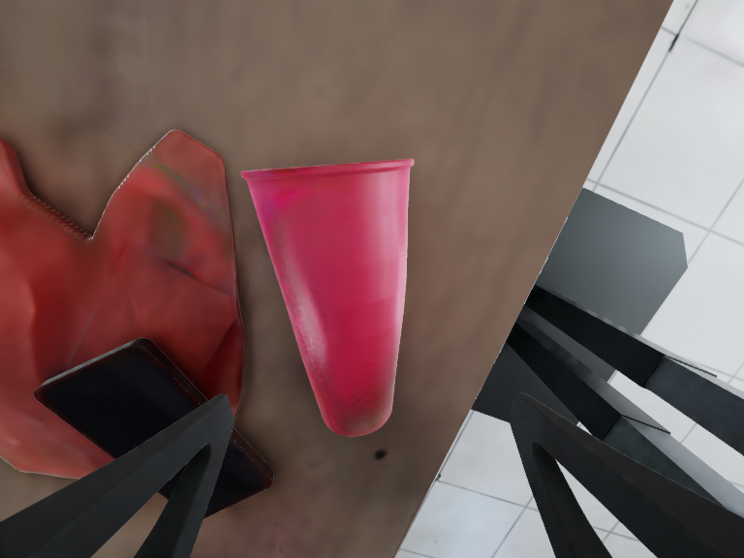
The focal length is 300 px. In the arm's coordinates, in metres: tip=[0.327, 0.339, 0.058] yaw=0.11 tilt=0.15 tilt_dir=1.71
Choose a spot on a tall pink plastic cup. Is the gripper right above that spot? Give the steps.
Tall pink plastic cup: pixel (347, 205)
Going straight down, the gripper lands at: (372, 338)
Offset right in the image ≈ -0.010 m
Offset up in the image ≈ 0.067 m
Image right, in the arm's axes = (cos(yaw), sin(yaw)) = (cos(0.11), sin(0.11)) = (0.994, 0.110)
Image up, in the arm's axes = (-sin(yaw), cos(yaw)) = (-0.110, 0.994)
Move = offset right × image right + offset up × image up = -0.010 × (0.994, 0.110) + 0.067 × (-0.110, 0.994) = (-0.017, 0.065) m
Target = tip + move = (0.327, 0.339) + (-0.017, 0.065) = (0.310, 0.404) m
Length of the move = √((-0.017)² + 0.065²) = 0.067 m
Lined up (within 0.02 m)? 0.067 ≥ 0.02, so no
